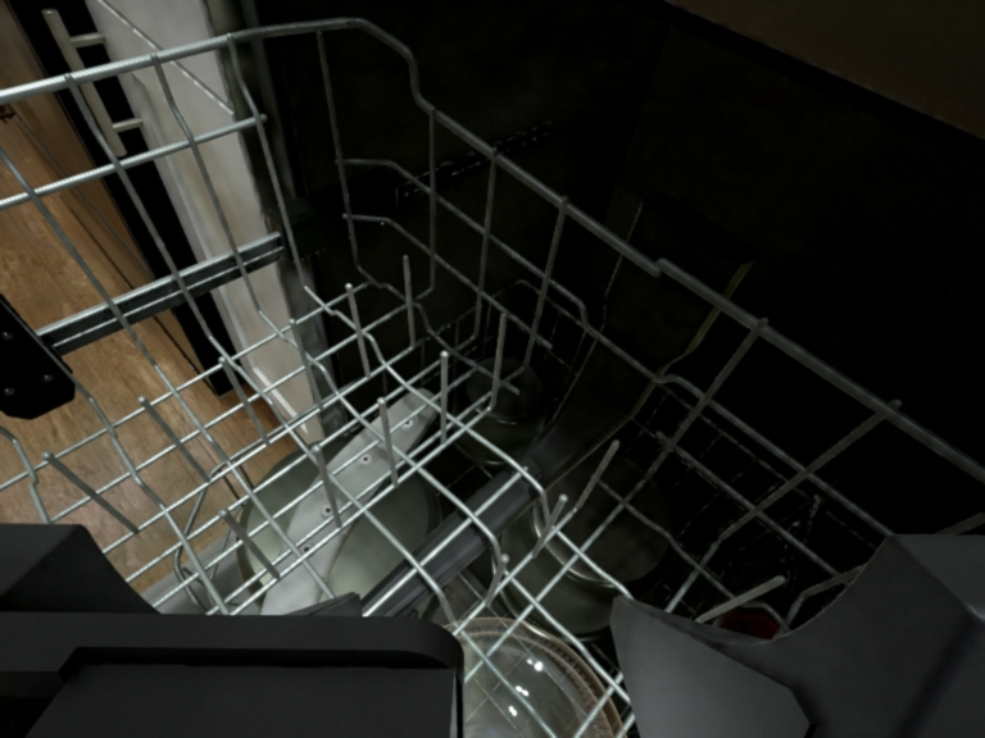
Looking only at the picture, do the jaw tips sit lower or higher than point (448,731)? higher
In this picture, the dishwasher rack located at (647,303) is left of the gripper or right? right
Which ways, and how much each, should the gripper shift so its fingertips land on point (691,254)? right by 9.7 cm / up by 7.1 cm / forward by 14.1 cm
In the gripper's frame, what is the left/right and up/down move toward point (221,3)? left by 16.2 cm / up by 19.2 cm
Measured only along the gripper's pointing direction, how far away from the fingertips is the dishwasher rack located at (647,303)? approximately 16.5 cm
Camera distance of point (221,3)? approximately 31.5 cm
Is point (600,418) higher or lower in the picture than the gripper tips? higher
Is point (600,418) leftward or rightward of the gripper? right
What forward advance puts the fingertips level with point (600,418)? approximately 18.5 cm
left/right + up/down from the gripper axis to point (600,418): right by 7.2 cm / down by 4.7 cm
